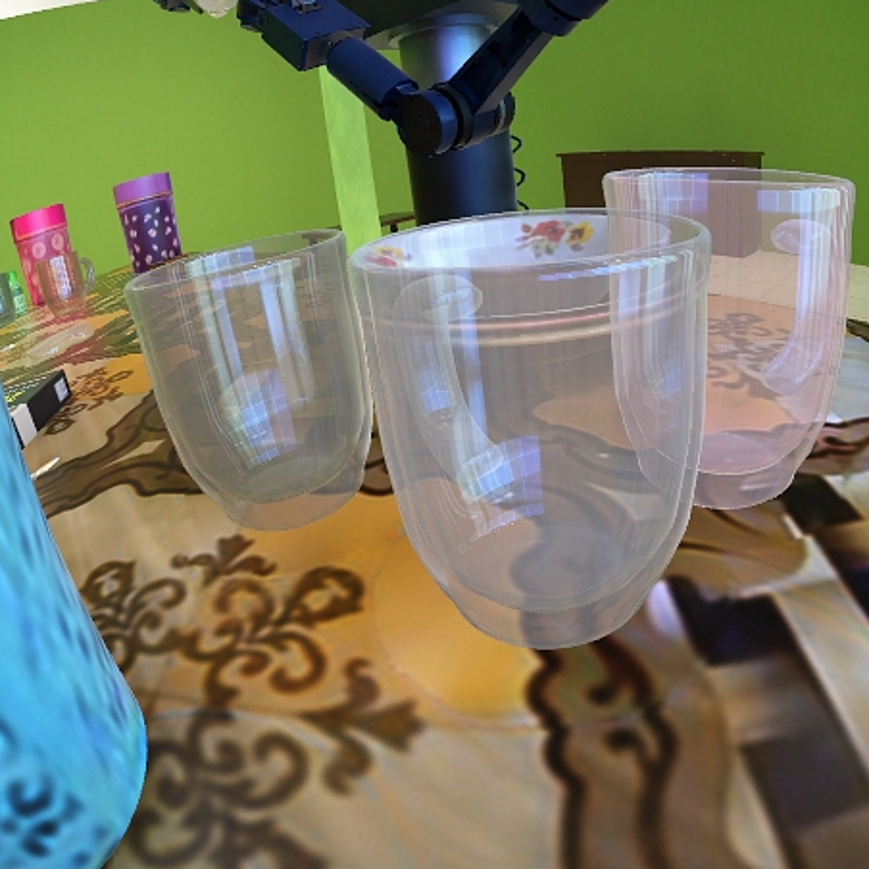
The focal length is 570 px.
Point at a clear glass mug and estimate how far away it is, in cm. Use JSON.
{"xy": [247, 383], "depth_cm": 15.1}
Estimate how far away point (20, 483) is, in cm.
7.9
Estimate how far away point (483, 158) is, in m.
0.735
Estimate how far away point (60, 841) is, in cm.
6.2
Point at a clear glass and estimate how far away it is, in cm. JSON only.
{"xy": [508, 377], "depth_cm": 8.8}
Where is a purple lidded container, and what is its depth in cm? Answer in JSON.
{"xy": [139, 223], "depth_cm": 96.4}
